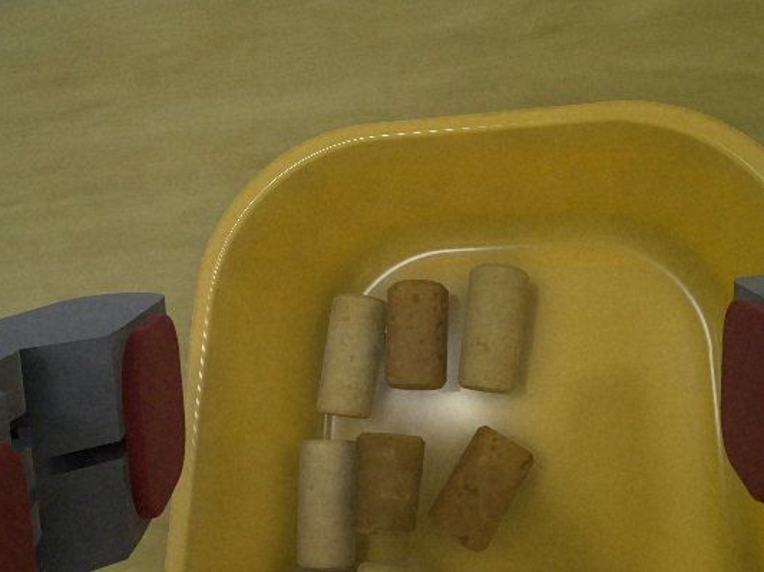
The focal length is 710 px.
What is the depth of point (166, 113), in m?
0.305
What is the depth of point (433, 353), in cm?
23.1
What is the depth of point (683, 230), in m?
0.227
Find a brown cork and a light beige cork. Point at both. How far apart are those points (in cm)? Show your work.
Brown cork: at (423, 353), depth ≈ 22.9 cm
Light beige cork: at (496, 361), depth ≈ 22.5 cm
Difference across the image ≈ 2.3 cm
Depth difference = 22.9 − 22.5 = 0.4 cm
Distance = √(difference across the image² + depth difference²) = √(2.3² + 0.4²) = 2.3 cm
